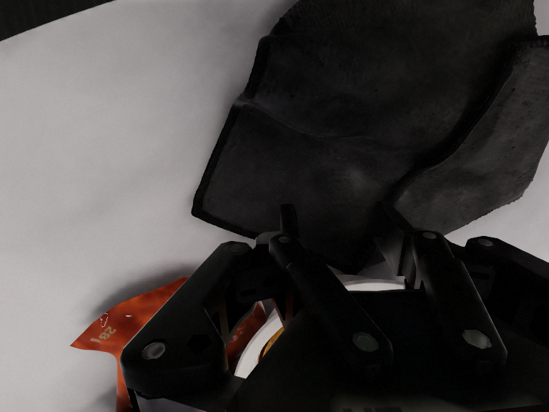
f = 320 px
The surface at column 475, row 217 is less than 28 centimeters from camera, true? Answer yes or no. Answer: yes
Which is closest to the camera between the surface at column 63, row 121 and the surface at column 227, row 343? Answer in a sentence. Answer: From the camera's viewpoint, the closer of the surface at column 63, row 121 and the surface at column 227, row 343 is the surface at column 227, row 343.
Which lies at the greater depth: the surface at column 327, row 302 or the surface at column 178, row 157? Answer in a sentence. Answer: Of the surface at column 327, row 302 and the surface at column 178, row 157, the camera is farther from the surface at column 178, row 157.
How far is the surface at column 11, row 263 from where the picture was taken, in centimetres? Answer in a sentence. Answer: Along the camera's viewing axis, the surface at column 11, row 263 is 21.3 centimeters out.
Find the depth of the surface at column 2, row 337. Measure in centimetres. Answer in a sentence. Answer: The surface at column 2, row 337 appears at a camera distance of 22.8 centimeters.
